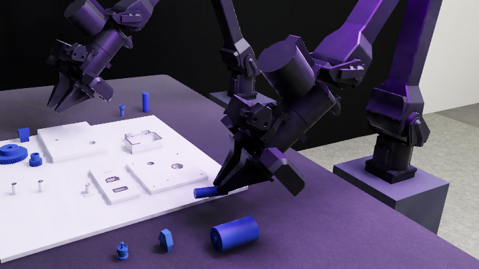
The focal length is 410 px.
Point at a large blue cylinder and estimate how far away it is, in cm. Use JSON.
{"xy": [218, 234], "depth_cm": 53.2}
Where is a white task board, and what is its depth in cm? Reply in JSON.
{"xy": [78, 161], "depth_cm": 76.7}
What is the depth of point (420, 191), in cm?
70.5
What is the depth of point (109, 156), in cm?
78.8
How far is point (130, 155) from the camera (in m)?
0.80
